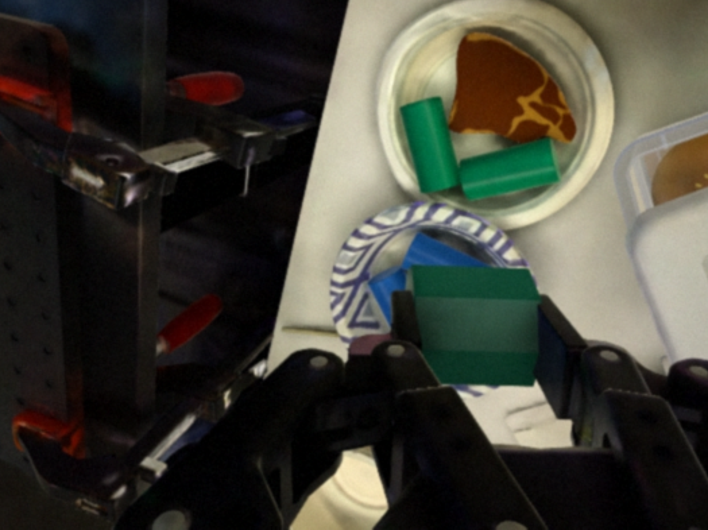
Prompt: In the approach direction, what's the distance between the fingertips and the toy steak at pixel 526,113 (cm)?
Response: 16.9 centimetres.

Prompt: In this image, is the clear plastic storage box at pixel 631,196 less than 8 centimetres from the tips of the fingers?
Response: No.

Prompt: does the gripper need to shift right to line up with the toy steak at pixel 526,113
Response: Yes.

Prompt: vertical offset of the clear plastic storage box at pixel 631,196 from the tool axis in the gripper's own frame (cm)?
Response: Up by 2.8 centimetres.

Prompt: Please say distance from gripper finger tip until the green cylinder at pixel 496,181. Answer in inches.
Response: 6.7 inches.

